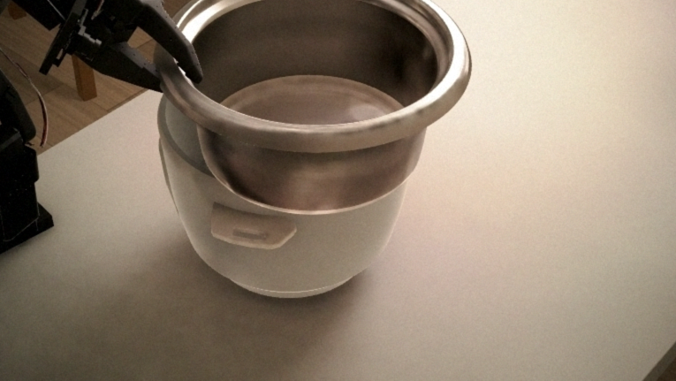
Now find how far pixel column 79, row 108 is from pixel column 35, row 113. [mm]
89

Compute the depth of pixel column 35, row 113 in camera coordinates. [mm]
2393

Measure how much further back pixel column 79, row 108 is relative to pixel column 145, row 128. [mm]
1208

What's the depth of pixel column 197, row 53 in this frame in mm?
863

